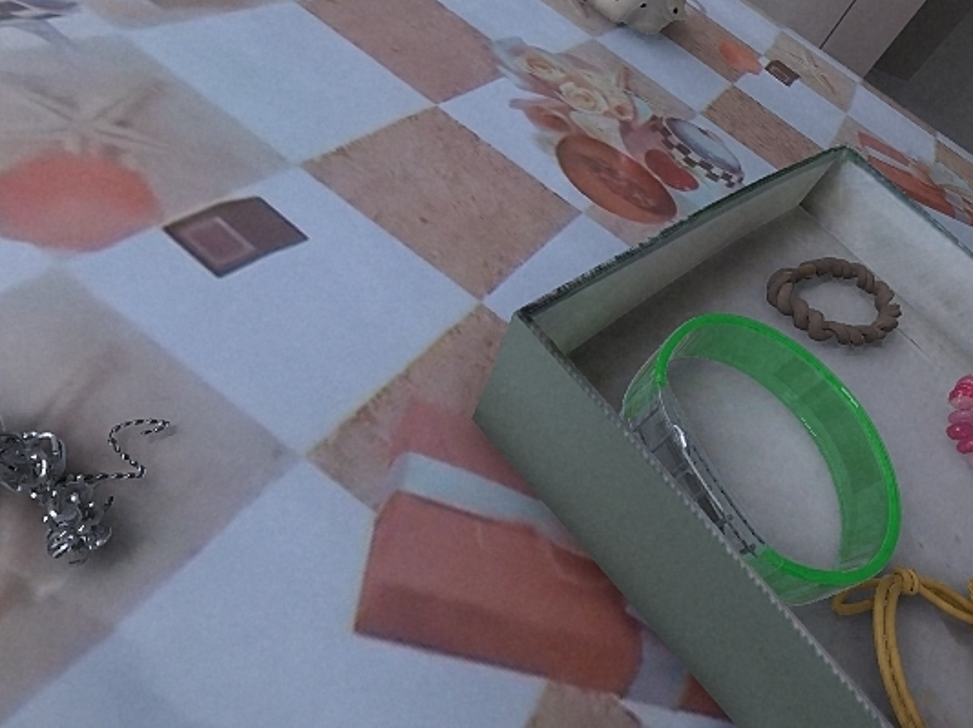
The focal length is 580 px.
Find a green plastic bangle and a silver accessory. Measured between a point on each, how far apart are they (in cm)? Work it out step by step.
Green plastic bangle: at (815, 382), depth ≈ 16.4 cm
Silver accessory: at (10, 455), depth ≈ 9.4 cm
Offset in the image plane ≈ 16.1 cm
Depth offset = 16.4 − 9.4 = 7.0 cm
Distance = √(offset in the image plane² + depth offset²) = √(16.1² + 7.0²) = 17.6 cm
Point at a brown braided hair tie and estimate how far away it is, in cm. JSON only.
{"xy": [807, 269], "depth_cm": 22.0}
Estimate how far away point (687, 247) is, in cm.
17.2
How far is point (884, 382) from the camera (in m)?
0.21
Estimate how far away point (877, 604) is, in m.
0.13
